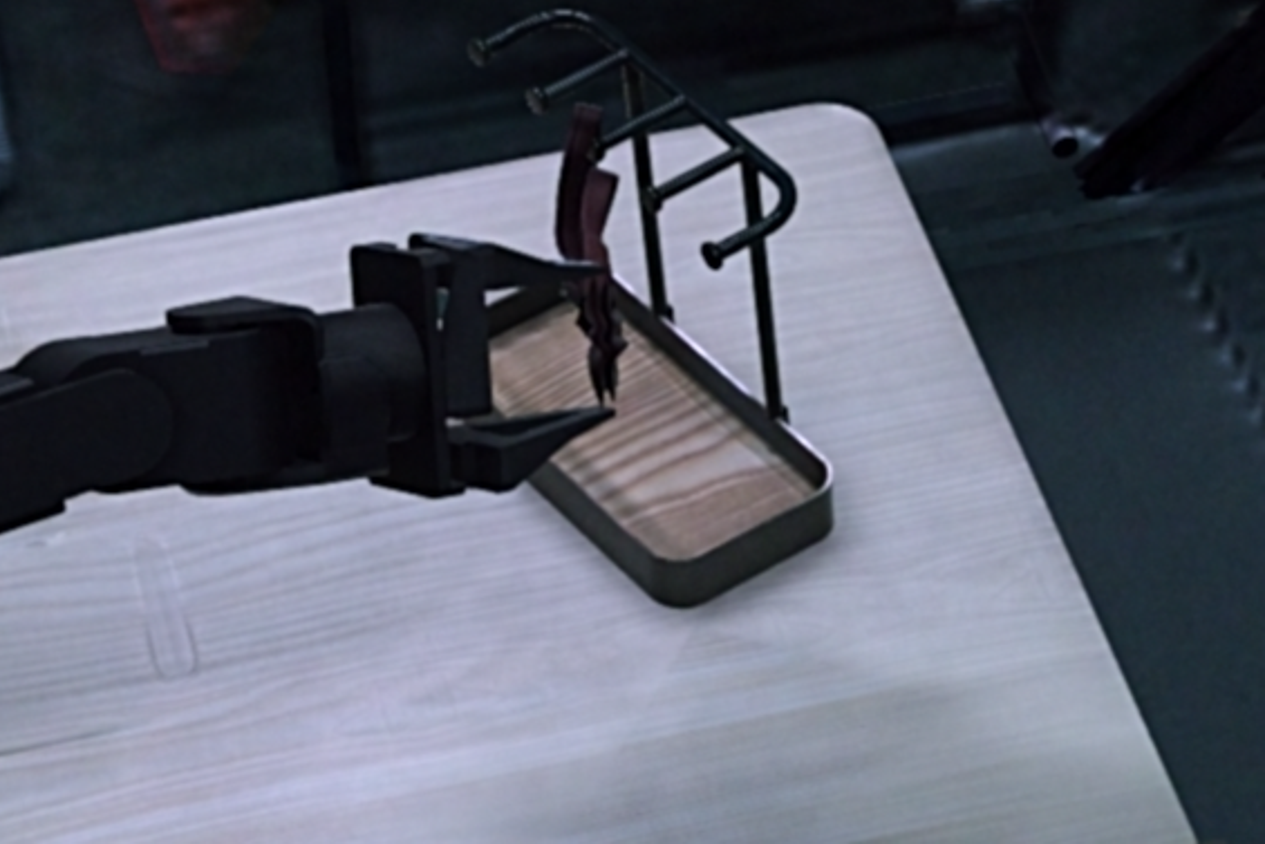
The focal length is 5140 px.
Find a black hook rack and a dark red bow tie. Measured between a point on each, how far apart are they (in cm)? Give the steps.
Black hook rack: pixel (737, 495), depth: about 234.4 cm
Dark red bow tie: pixel (578, 202), depth: about 227.9 cm
Offset in the image plane: about 15.2 cm
Depth offset = 234.4 - 227.9 = 6.5 cm
Total distance = sqrt(offset in the image plane^2 + depth offset^2) = sqrt(15.2^2 + 6.5^2) = 16.5 cm
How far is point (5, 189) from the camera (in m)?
3.607
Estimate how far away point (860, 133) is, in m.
2.546
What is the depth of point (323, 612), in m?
2.320
